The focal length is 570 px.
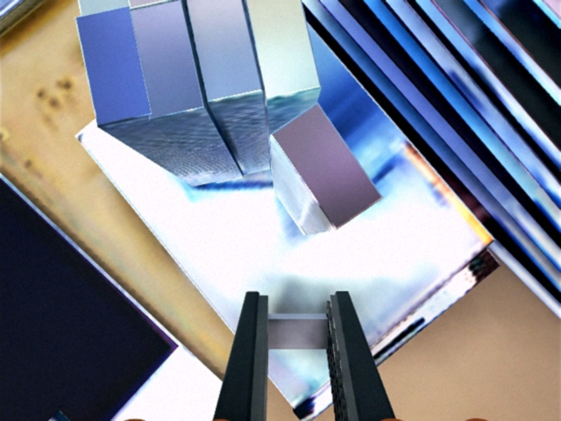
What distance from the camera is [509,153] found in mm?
252

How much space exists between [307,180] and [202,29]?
3.2cm

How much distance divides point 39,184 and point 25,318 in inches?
2.45

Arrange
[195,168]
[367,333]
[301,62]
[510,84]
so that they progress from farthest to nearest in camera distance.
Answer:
[510,84], [367,333], [195,168], [301,62]

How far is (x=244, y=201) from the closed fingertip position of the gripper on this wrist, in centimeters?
4.7

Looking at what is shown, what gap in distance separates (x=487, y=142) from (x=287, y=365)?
0.13 meters

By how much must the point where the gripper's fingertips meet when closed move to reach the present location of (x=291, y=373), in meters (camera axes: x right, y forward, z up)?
(-0.002, 0.011, -0.020)

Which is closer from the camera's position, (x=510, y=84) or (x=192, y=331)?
(x=510, y=84)

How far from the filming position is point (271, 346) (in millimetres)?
187

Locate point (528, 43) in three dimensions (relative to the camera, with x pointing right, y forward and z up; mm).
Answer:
(103, 237, 69)

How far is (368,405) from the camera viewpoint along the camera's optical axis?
139 millimetres

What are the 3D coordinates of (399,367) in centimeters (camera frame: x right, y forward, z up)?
(5.5, 26.7, -7.3)

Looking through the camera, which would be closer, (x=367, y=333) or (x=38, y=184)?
(x=367, y=333)

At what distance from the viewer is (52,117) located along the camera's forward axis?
0.890ft

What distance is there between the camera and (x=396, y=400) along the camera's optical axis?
26.6 cm

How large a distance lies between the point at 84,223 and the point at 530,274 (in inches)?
8.31

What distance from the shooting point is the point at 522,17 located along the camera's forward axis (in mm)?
239

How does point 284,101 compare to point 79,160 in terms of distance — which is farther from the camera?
point 79,160

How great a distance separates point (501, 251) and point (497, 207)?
0.02m

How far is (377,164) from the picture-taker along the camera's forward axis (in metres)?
0.21

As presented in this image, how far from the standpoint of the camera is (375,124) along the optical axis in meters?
0.21

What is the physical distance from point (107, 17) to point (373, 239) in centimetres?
13.4

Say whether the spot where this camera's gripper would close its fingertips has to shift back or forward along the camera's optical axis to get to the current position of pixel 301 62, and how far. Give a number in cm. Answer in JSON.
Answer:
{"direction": "back", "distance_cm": 9.5}

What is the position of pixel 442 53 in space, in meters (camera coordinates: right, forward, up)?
(0.070, 0.247, 0.068)

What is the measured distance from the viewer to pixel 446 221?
20.8cm

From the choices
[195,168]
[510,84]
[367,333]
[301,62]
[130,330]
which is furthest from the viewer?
[130,330]

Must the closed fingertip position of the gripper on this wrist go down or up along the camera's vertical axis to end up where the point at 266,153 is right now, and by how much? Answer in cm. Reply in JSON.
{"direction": "up", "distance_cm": 5.5}
